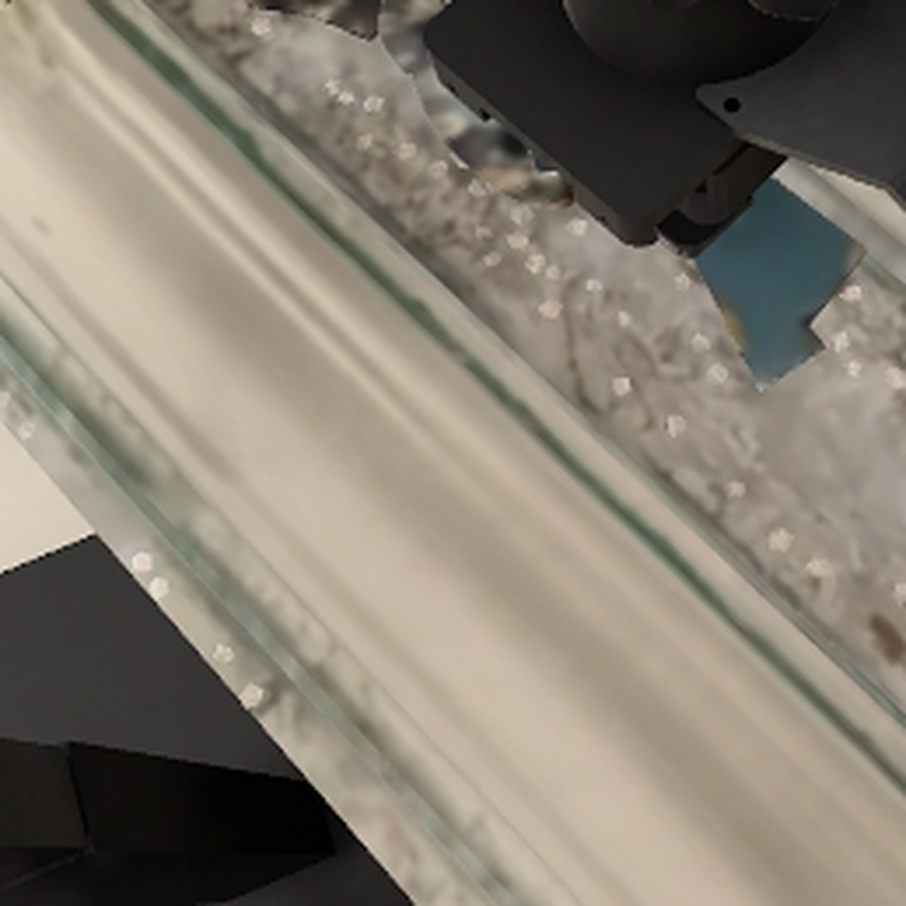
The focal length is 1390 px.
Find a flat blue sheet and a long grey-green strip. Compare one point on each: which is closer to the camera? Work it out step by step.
Flat blue sheet: pixel (795, 278), depth ≈ 36.8 cm
Long grey-green strip: pixel (470, 348), depth ≈ 40.9 cm
Depths: 36.8 < 40.9
Closer: flat blue sheet
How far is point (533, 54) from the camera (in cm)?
28.1
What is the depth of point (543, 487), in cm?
39.4
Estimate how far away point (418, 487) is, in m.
0.399
